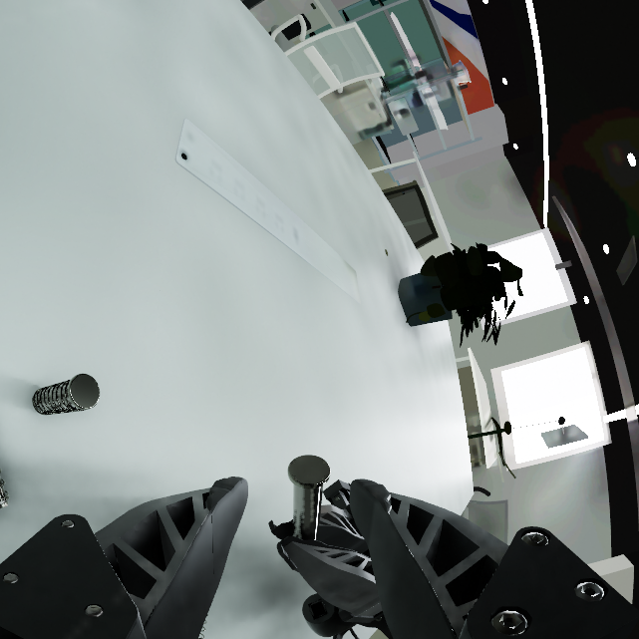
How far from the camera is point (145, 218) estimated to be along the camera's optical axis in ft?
0.88

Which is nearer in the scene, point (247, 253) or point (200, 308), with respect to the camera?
point (200, 308)

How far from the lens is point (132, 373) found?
0.23 meters

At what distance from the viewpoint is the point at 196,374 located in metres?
0.28

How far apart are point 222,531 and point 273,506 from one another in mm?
270

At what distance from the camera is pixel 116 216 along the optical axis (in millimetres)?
240

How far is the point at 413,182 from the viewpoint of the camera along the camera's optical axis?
127.9 cm

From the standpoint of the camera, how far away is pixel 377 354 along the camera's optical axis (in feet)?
2.32

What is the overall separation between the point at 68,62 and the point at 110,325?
23.1 centimetres

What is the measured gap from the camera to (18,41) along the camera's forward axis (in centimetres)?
15.6

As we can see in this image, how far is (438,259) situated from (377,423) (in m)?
0.42

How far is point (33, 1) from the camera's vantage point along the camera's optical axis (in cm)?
16.1

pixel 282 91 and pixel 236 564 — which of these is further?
pixel 282 91

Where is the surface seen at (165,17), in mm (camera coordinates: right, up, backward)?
(-194, 390, -333)

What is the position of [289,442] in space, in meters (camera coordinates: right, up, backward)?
(-0.031, -0.130, -0.374)

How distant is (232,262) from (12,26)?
314mm

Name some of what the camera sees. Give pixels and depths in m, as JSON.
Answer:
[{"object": "silver metal pin", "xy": [303, 479], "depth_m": 0.127}, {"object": "metal spring", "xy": [70, 409], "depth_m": 0.139}, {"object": "potted plant", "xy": [418, 296], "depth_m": 0.980}]
